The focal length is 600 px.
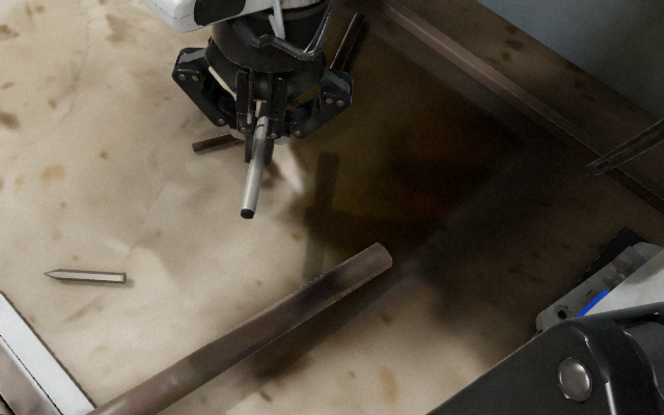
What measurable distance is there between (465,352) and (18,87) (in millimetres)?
506

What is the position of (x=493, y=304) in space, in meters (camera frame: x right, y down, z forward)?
(0.140, 0.084, 0.526)

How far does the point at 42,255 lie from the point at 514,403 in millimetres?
493

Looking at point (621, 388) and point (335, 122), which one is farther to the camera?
point (335, 122)

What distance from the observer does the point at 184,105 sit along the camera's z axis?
0.624m

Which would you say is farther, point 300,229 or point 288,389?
point 300,229

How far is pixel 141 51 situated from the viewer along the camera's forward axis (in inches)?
26.08

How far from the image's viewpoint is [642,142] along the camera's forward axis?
663mm

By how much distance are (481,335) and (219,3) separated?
343 mm

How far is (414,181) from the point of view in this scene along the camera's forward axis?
59.5 centimetres

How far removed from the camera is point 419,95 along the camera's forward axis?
66.5cm

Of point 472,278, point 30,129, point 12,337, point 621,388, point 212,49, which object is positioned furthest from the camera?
point 30,129

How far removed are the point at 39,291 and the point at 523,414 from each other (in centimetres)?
47.6

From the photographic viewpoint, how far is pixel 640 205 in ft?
1.996

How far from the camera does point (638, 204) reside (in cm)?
60.9

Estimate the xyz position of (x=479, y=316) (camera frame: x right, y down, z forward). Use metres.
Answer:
(0.127, 0.094, 0.518)

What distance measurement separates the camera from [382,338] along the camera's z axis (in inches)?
19.65
